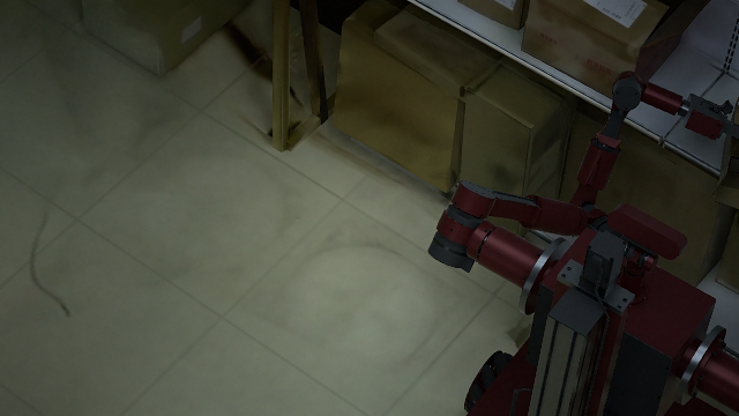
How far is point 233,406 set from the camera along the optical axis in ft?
15.22

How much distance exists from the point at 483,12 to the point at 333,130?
2.670 ft

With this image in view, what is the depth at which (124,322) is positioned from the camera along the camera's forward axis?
478.1 cm

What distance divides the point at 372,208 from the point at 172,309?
61.8 centimetres

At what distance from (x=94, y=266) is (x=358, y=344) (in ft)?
2.37

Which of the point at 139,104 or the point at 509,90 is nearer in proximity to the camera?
the point at 509,90

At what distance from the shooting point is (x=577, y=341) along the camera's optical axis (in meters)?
3.44

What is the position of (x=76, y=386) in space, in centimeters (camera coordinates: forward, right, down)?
(465.5, -72.3, 44.1)

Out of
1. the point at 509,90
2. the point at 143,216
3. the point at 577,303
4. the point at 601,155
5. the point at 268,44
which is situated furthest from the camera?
the point at 268,44

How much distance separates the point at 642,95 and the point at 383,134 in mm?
993

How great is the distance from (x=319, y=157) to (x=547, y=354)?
174.3 cm

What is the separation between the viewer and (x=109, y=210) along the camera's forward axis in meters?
5.01

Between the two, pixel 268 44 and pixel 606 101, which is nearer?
pixel 606 101

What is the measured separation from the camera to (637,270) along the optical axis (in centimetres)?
366.6

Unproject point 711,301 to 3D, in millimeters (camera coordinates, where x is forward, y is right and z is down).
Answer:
(3740, 679, 184)

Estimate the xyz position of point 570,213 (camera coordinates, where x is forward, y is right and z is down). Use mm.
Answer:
(4083, 436, 11)

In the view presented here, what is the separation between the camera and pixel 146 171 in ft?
16.72

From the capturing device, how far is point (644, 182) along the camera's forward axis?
4643 millimetres

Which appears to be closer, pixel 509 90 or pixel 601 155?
pixel 601 155

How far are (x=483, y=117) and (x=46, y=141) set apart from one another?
1.28 metres

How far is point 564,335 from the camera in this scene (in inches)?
136.07

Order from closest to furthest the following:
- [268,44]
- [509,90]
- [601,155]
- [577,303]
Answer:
1. [577,303]
2. [601,155]
3. [509,90]
4. [268,44]

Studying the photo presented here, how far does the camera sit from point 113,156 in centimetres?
512.5
